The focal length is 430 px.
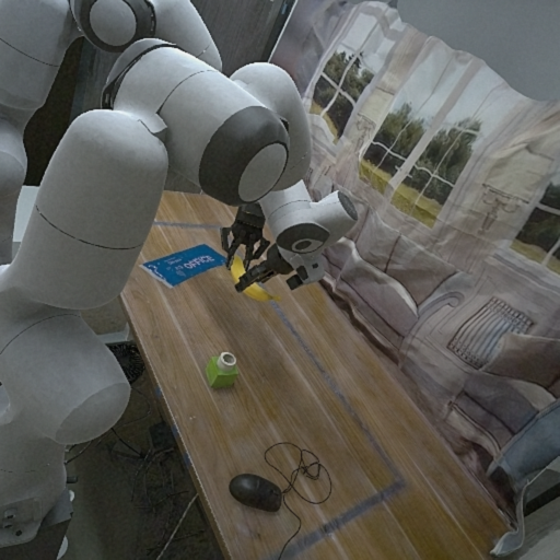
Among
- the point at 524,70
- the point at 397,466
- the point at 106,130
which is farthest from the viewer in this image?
the point at 524,70

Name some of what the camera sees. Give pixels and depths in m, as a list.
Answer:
- yellow banana [254,291]: 1.044 m
- black computer mouse [249,485]: 0.848 m
- blue plastic bag [184,267]: 1.327 m
- green block [219,375]: 1.006 m

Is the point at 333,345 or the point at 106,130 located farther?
the point at 333,345

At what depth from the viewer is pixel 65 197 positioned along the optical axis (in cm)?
38.6

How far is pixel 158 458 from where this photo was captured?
1.749 metres

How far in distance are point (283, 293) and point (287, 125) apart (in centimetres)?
101.9

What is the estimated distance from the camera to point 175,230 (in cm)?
147.5

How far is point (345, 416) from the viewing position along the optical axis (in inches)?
45.24

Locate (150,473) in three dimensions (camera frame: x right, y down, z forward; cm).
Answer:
(-50.8, 75.6, 170.2)

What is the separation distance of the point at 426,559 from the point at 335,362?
1.746 feet

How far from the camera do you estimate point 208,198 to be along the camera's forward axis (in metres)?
1.750

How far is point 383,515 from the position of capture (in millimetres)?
965

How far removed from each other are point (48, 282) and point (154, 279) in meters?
0.828

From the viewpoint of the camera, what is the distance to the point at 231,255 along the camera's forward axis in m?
1.093

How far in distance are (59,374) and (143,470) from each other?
1428 mm

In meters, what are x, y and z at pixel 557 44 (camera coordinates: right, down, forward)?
(1.083, -0.921, 1.697)

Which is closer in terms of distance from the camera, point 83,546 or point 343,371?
point 343,371

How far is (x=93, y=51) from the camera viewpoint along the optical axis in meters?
2.313
